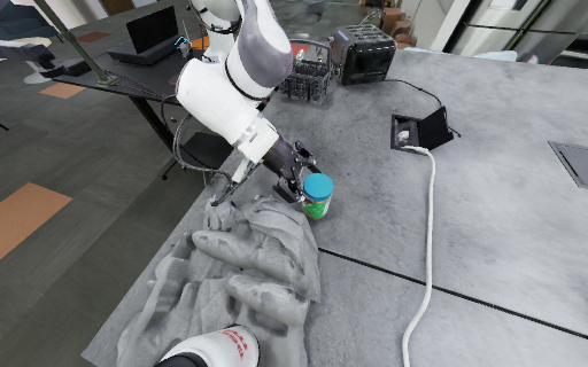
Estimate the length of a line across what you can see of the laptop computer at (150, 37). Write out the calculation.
True size: about 43.2 cm
Endpoints: (109, 54), (177, 28)
Size in pixels = sqrt((177 - 109)^2 + (54 - 28)^2) = 73 px
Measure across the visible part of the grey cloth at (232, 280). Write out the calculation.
True size: about 38.2 cm
Endpoints: (149, 280), (320, 280)
Size in pixels = 320 - 149 = 171 px
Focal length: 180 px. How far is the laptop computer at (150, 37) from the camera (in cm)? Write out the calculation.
Distance from the camera = focal length * true size / size in pixels = 180 * 43.2 / 73 = 106.5 cm
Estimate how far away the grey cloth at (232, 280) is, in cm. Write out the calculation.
Distance from the camera = focal length * true size / size in pixels = 180 * 38.2 / 171 = 40.2 cm
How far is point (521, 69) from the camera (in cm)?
103.7
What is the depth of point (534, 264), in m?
0.444
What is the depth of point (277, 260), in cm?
37.1
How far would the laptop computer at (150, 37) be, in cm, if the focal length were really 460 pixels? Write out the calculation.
Distance from the camera = focal length * true size / size in pixels = 460 * 43.2 / 73 = 272.2 cm
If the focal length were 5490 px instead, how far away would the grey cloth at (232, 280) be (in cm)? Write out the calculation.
Distance from the camera = focal length * true size / size in pixels = 5490 * 38.2 / 171 = 1226.4 cm
